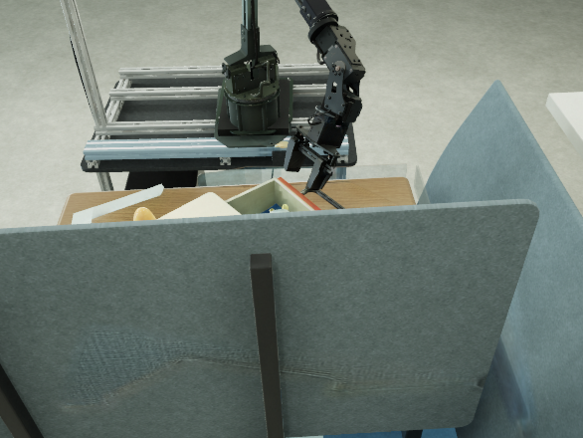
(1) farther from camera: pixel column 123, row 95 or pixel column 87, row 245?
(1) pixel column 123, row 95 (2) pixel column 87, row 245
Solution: (1) pixel column 123, row 95
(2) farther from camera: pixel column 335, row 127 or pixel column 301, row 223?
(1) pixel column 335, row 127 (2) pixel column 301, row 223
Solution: (1) pixel column 335, row 127
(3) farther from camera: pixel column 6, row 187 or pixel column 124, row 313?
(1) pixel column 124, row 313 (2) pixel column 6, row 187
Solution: (2) pixel column 6, row 187
